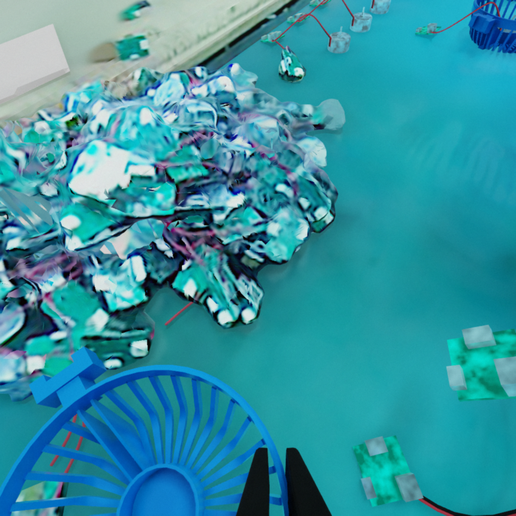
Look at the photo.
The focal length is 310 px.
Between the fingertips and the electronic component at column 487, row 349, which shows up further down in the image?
the fingertips
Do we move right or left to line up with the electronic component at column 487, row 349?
right
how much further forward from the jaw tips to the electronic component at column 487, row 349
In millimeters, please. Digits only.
16
